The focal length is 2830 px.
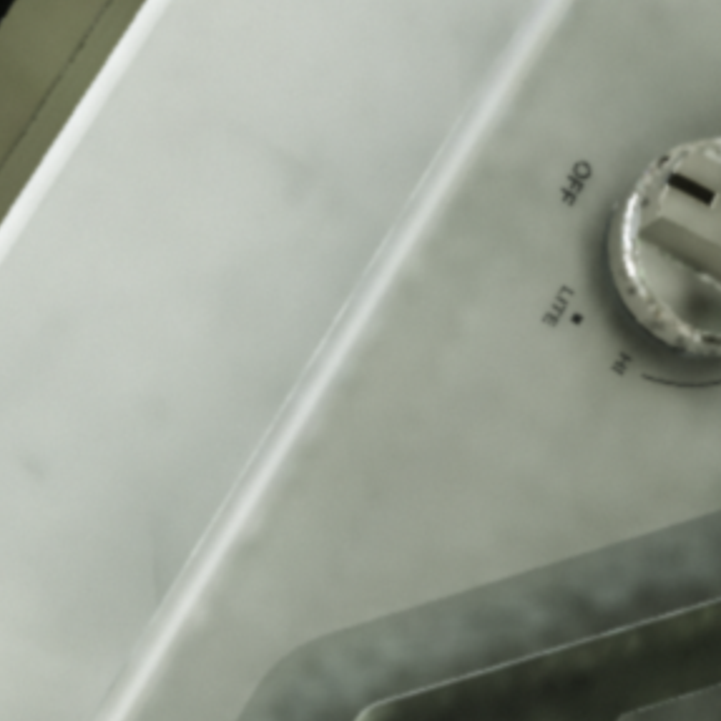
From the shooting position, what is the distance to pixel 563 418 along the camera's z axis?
1.890 ft

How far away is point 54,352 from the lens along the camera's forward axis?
56.2 centimetres

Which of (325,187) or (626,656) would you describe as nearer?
(626,656)

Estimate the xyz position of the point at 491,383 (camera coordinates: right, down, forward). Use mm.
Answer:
(26, 5, 574)

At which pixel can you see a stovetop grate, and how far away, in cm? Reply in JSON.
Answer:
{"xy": [556, 682], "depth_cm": 53.3}

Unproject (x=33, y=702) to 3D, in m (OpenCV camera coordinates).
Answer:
(-0.064, 0.067, 0.554)

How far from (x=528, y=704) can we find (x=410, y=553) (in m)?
0.048

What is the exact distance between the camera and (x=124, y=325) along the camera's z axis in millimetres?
566

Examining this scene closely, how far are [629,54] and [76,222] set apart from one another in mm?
121

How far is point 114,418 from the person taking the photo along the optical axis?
56.3 centimetres

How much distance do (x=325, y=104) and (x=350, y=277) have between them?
0.036 m

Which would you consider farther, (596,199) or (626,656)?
(596,199)

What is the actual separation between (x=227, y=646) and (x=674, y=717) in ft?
0.350

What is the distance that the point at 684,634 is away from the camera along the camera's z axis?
540mm

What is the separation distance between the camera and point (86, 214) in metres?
0.566

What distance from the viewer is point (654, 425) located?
57.9 centimetres

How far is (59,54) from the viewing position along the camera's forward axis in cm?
152.7
